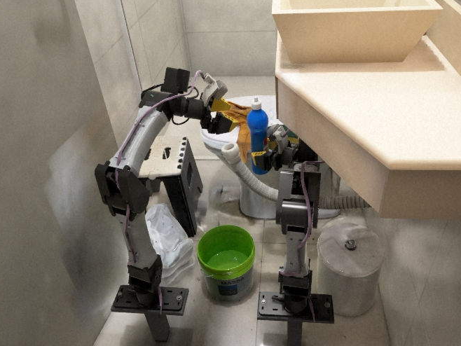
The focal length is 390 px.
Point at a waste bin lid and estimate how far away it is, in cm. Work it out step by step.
Location: (342, 247)
Opposite edges: (317, 250), (384, 250)
Size in pixels = 384 - 317 = 67 px
Actual size ≈ 20.6 cm
Depth = focal length * actual size / size in pixels = 390 * 20.6 / 67 = 119.9 cm
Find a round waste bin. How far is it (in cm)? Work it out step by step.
Location: (342, 290)
Opposite edges: (316, 282), (375, 293)
Size in pixels = sqrt((375 - 316)^2 + (293 - 282)^2) = 60 px
Actual size ≈ 18.8 cm
Depth = focal length * actual size / size in pixels = 390 * 18.8 / 60 = 122.2 cm
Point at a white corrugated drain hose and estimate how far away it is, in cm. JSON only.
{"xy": [256, 187], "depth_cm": 111.5}
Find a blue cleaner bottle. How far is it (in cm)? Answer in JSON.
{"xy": [259, 134], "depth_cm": 118.1}
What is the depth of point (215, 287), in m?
1.297
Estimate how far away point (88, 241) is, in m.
1.165
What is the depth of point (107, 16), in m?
1.519
